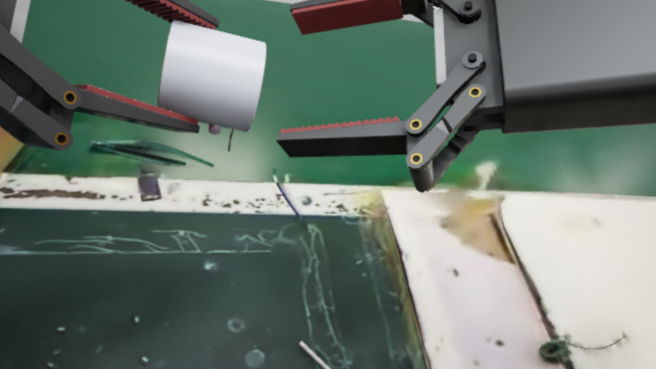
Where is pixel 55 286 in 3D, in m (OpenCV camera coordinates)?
(-0.251, 0.095, 0.450)

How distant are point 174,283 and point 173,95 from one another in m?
0.26

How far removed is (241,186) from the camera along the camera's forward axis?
58.7 cm

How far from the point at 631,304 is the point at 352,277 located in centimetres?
34.2

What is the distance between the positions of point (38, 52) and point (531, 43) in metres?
0.69

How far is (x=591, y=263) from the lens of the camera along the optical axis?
0.61 m

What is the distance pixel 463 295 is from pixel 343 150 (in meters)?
0.33

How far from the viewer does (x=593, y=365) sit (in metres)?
0.51

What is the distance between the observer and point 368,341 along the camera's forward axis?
1.596ft

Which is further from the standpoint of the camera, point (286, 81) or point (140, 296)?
point (286, 81)

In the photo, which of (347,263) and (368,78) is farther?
(368,78)

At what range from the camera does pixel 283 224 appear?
0.56 m

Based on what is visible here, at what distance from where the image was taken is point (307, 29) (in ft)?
1.08

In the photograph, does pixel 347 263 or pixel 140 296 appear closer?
pixel 140 296

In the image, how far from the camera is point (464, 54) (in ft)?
0.87

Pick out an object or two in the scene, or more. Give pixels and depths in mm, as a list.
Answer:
- white plastic housing (194, 70): 272 mm
- tweezers (107, 146): 598 mm

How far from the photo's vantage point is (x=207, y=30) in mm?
284

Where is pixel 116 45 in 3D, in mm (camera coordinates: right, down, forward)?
(-324, -213, 748)
